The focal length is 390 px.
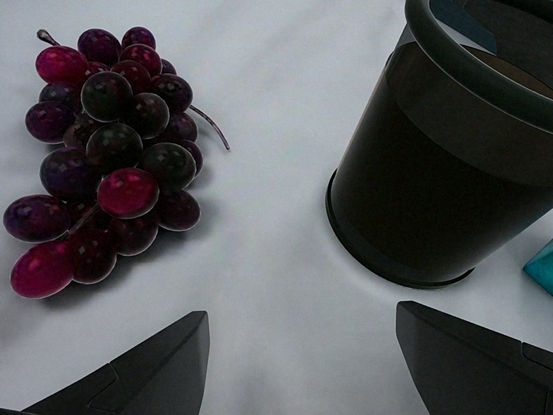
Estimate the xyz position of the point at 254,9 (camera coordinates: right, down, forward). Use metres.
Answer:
(-0.017, -0.155, 0.307)

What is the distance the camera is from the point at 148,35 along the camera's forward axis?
20.4 centimetres

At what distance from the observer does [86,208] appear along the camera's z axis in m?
0.15

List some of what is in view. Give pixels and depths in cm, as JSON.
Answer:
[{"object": "grapes", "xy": [134, 118], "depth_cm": 15.8}]

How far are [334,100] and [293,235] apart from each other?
0.11m

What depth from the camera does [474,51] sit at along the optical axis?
0.17 metres

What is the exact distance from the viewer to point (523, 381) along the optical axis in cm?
6.0

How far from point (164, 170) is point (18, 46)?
0.499 ft

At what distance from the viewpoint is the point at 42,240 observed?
141 mm

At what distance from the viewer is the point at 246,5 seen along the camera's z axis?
0.31 m

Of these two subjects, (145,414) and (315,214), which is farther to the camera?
(315,214)

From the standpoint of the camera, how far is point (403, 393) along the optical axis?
15.0cm

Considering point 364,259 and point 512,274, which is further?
point 512,274

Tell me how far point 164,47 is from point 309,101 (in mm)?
99

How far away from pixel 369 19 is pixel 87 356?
1.086ft

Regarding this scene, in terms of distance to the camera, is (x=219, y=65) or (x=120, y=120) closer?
(x=120, y=120)

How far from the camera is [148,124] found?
160mm

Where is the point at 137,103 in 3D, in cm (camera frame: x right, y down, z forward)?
(-5.6, -4.2, 15.8)
